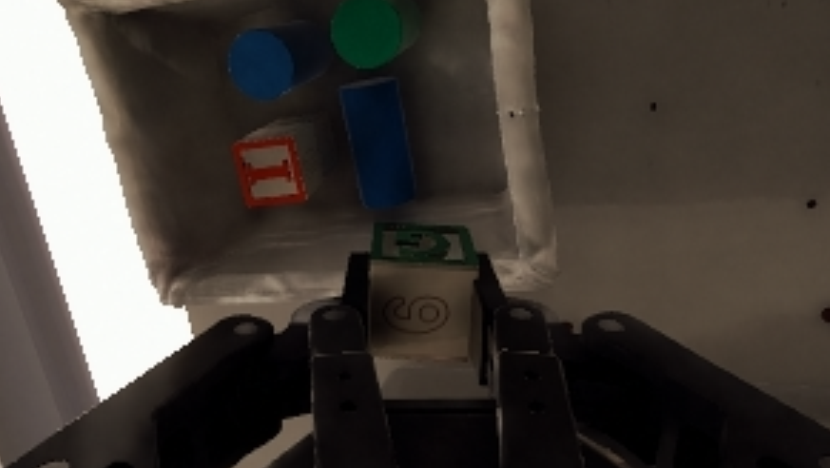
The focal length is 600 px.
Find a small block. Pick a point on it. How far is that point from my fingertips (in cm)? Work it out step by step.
Where the fingertips would meet: at (418, 282), depth ≈ 18.2 cm
Small block: at (432, 318), depth ≈ 16.3 cm
Forward = object depth − fingertip depth = 16.3 − 18.2 = -1.9 cm
Right of the fingertips ≈ 0.3 cm
Down from the fingertips ≈ 0.8 cm
Total distance = √(forward² + right² + down²) = √((-1.9)² + 0.3² + 0.8²) = 2.1 cm
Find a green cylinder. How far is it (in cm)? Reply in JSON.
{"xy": [357, 41], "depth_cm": 23.8}
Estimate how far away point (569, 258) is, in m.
0.328
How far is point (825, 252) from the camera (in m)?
0.302
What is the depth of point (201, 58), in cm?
30.7
